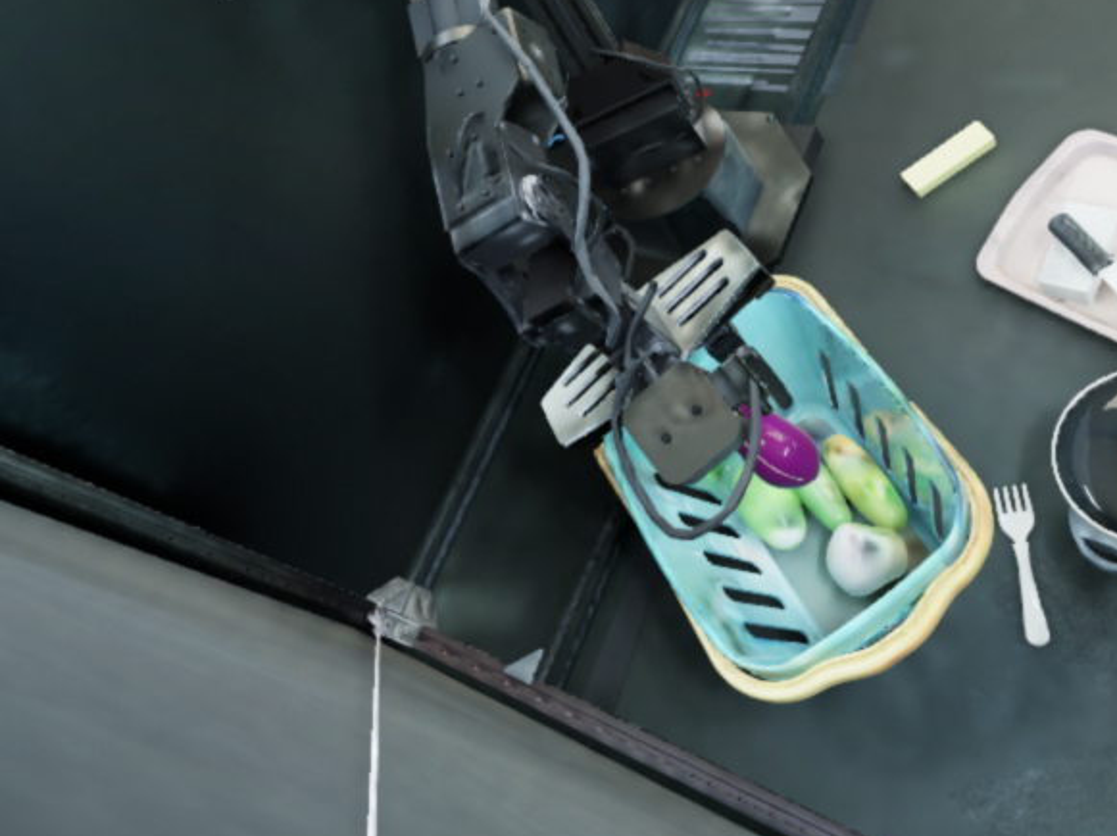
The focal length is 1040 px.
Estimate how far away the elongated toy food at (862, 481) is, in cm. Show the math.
Physical size ≈ 8.2 cm
Opposite edges: (824, 444), (905, 524)
Size in the image = √((905 - 824)² + (524 - 444)²) = 114 px
Depth = focal length · physical size / size in the image = 1040 · 8.2 / 114 = 74.8 cm
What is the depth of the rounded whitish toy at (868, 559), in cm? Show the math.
Physical size ≈ 5.3 cm
Opposite edges: (826, 559), (906, 559)
Size in the image = 906 - 826 = 80 px
Depth = focal length · physical size / size in the image = 1040 · 5.3 / 80 = 68.9 cm
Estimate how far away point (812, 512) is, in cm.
75.6
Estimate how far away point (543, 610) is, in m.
0.85
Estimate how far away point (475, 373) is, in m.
1.01
